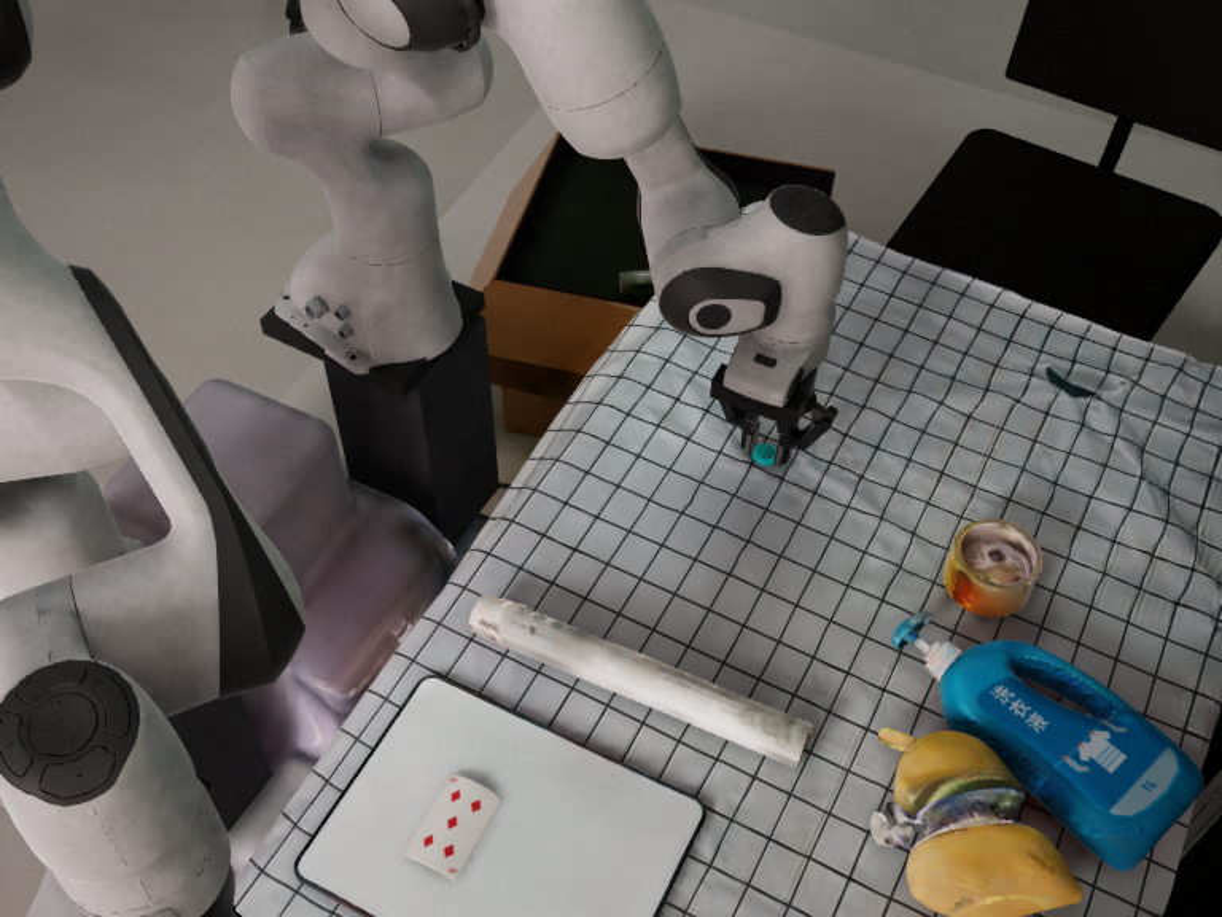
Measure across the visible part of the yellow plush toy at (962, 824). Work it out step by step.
Physical size: about 11.5 cm
Edges: (908, 857), (1022, 790)
Size in pixels = sqrt((1022 - 908)^2 + (857 - 790)^2) = 132 px
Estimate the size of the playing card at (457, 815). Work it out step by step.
Physical size: about 8.6 cm
Edges: (428, 866), (478, 781)
Size in pixels = sqrt((478 - 428)^2 + (866 - 781)^2) = 99 px
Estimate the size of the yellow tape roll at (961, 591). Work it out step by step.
Physical size: about 10.0 cm
Edges: (975, 613), (1010, 522)
Size in pixels = sqrt((1010 - 975)^2 + (613 - 522)^2) = 97 px
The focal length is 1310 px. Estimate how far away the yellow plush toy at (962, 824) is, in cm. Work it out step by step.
Distance from the camera = focal length * physical size / size in pixels = 1310 * 11.5 / 132 = 114.1 cm
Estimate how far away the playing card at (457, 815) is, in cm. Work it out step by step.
Distance from the camera = focal length * physical size / size in pixels = 1310 * 8.6 / 99 = 113.8 cm
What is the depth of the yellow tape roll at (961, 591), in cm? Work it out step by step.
Distance from the camera = focal length * physical size / size in pixels = 1310 * 10.0 / 97 = 135.1 cm
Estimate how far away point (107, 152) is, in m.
2.774
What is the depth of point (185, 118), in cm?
285.1
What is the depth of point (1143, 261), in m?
1.937
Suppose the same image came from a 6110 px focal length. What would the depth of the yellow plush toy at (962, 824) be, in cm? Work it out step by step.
Distance from the camera = focal length * physical size / size in pixels = 6110 * 11.5 / 132 = 532.3 cm
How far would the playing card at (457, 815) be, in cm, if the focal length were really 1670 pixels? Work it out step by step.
Distance from the camera = focal length * physical size / size in pixels = 1670 * 8.6 / 99 = 145.1 cm
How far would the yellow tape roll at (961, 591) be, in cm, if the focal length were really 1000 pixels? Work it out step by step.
Distance from the camera = focal length * physical size / size in pixels = 1000 * 10.0 / 97 = 103.1 cm
